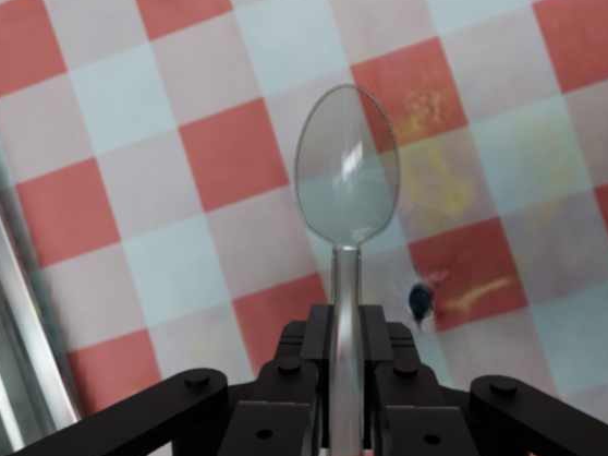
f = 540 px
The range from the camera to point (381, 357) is 12.1 cm.
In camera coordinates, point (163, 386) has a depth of 10.8 cm.
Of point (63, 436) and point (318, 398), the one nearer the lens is point (63, 436).
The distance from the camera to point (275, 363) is 11.6 cm.
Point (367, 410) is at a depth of 12.2 cm.
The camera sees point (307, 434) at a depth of 9.0 cm.
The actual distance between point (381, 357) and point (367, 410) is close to 1.3 cm.
